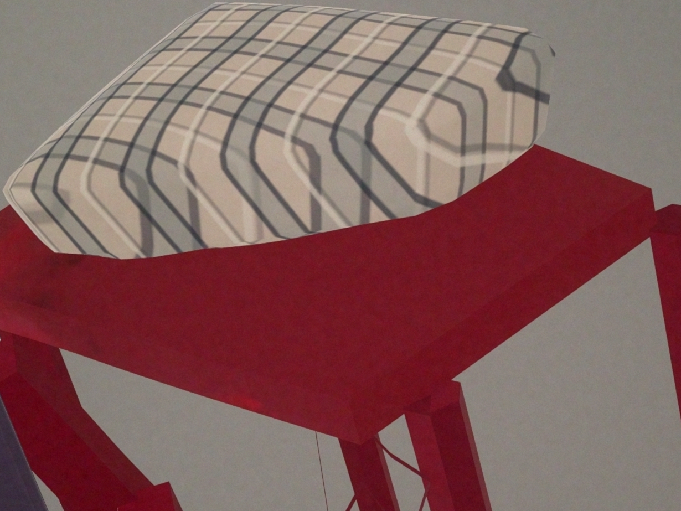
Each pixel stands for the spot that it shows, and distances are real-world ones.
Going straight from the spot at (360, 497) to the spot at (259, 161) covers 0.57 m.
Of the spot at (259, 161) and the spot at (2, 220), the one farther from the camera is the spot at (2, 220).
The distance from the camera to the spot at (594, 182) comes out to 1.06 m.
